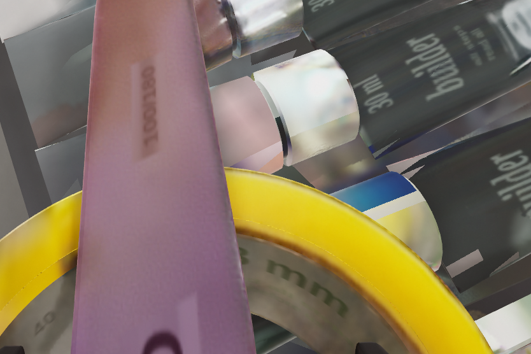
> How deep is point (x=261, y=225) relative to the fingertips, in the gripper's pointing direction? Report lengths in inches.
1.1
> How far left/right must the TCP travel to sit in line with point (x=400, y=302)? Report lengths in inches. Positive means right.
+1.4
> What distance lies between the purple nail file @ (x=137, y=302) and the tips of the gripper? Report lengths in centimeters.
1.3
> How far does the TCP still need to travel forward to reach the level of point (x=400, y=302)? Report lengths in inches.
0.6
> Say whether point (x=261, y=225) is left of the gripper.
No.
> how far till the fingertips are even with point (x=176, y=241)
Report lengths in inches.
0.6
